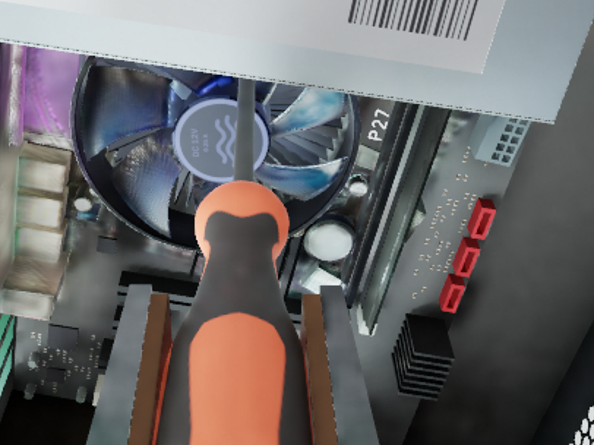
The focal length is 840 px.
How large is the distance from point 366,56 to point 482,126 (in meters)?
0.17

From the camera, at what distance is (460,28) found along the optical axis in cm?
17.3

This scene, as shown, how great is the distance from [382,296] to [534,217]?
0.270 ft

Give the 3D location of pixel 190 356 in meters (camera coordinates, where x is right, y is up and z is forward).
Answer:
(-0.016, -0.020, 0.125)

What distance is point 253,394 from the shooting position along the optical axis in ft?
0.38

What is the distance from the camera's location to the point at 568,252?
15.38 inches

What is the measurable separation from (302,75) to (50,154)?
0.18m

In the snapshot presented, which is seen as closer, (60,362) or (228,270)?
(228,270)

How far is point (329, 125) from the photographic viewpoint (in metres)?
0.30

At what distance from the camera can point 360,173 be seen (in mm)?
349

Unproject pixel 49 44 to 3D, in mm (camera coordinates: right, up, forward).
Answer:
(-52, 37, 172)

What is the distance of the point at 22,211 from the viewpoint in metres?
0.34

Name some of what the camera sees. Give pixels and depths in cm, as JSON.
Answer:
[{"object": "memory stick", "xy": [413, 201], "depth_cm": 33.0}]

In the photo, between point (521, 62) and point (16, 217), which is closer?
point (521, 62)

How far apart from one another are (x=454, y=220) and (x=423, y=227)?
0.043 ft

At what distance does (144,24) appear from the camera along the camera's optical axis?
0.17m

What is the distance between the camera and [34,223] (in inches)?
13.52

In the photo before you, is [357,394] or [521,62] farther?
[521,62]
